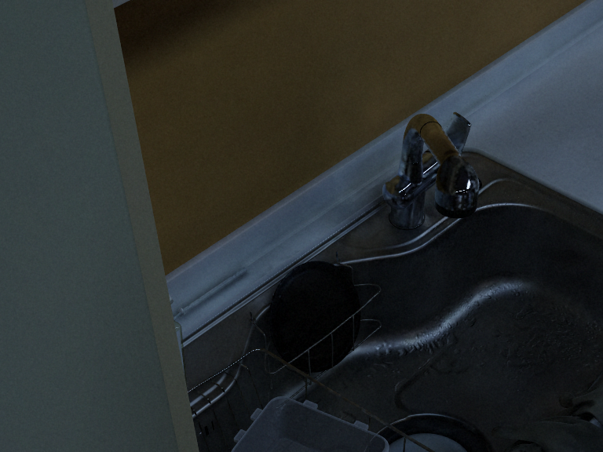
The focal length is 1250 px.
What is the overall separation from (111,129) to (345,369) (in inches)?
49.80

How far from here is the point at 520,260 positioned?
6.581ft

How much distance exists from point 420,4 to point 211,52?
0.420 metres

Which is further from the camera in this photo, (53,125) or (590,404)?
(590,404)

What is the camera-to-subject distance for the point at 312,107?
182.4cm

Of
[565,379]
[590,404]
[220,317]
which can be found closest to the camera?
[590,404]

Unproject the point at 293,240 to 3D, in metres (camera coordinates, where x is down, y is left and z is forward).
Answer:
(0.022, 0.012, 1.882)

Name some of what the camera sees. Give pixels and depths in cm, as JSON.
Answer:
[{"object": "faucet", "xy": [408, 201], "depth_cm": 184.5}]

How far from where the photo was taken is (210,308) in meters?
1.779

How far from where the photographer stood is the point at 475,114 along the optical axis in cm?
210.1

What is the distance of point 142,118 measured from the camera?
159.0cm

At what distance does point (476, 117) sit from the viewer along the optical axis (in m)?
2.096

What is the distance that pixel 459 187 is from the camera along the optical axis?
1553 millimetres

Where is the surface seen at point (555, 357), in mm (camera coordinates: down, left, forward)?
(202, -390, 1920)

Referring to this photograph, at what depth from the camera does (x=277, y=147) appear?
1.805 metres

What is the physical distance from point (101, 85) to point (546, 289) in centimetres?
141.6

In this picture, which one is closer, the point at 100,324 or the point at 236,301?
the point at 100,324

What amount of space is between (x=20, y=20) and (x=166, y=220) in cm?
107.1
